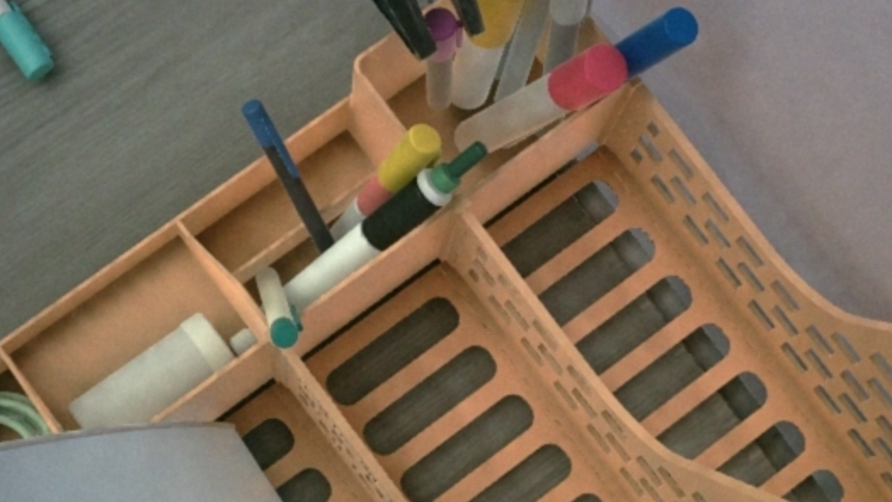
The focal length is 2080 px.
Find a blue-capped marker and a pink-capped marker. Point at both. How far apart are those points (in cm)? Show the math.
Blue-capped marker: pixel (666, 28), depth: about 70.7 cm
Pink-capped marker: pixel (608, 75), depth: about 72.8 cm
Difference in the image plane: about 2.3 cm
Depth difference = 72.8 - 70.7 = 2.1 cm
Straight-line distance = sqrt(difference in the image plane^2 + depth difference^2) = sqrt(2.3^2 + 2.1^2) = 3.1 cm
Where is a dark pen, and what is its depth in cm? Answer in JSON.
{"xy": [286, 177], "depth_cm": 74.3}
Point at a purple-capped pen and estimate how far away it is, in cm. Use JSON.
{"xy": [438, 17], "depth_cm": 65.9}
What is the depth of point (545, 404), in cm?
81.5
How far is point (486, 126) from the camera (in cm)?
80.3
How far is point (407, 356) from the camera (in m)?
0.821
